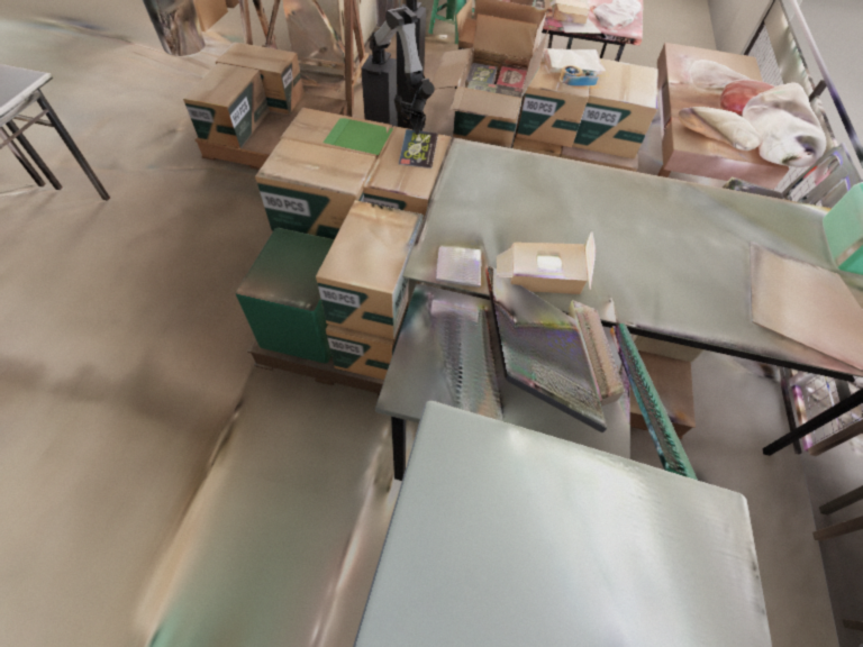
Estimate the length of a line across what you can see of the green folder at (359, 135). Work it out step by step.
Actual size ≈ 25.7 cm
Endpoints: (331, 129), (385, 141)
Size in pixels = √((385 - 331)² + (141 - 129)²) = 55 px
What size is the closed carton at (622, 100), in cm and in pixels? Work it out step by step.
Actual size ≈ 51.5 cm
Endpoints: (607, 153), (633, 64)
Size in pixels = √((633 - 607)² + (153 - 64)²) = 93 px
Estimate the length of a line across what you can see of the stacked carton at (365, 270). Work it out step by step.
Actual size ≈ 50.6 cm
Endpoints: (353, 330), (379, 205)
Size in pixels = √((379 - 353)² + (330 - 205)²) = 128 px
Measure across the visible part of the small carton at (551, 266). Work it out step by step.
Actual size ≈ 34.8 cm
Endpoints: (499, 277), (594, 259)
Size in pixels = √((594 - 499)² + (277 - 259)²) = 97 px
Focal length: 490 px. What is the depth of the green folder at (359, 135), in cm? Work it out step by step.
Distance from the camera = focal length × actual size / size in pixels = 490 × 25.7 / 55 = 229.0 cm
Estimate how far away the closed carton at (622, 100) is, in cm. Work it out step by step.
Distance from the camera = focal length × actual size / size in pixels = 490 × 51.5 / 93 = 271.3 cm
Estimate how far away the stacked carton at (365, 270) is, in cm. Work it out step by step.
Distance from the camera = focal length × actual size / size in pixels = 490 × 50.6 / 128 = 193.7 cm
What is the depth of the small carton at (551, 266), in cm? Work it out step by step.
Distance from the camera = focal length × actual size / size in pixels = 490 × 34.8 / 97 = 175.8 cm
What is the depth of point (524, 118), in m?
2.71
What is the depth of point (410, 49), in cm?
207.2
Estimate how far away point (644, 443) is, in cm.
222.3
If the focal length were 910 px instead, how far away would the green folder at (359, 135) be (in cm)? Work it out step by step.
Distance from the camera = focal length × actual size / size in pixels = 910 × 25.7 / 55 = 425.2 cm
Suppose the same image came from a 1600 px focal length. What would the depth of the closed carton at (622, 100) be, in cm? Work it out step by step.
Distance from the camera = focal length × actual size / size in pixels = 1600 × 51.5 / 93 = 886.0 cm
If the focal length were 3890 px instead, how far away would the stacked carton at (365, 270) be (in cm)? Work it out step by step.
Distance from the camera = focal length × actual size / size in pixels = 3890 × 50.6 / 128 = 1537.8 cm
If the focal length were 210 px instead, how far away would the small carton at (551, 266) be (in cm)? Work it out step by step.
Distance from the camera = focal length × actual size / size in pixels = 210 × 34.8 / 97 = 75.3 cm
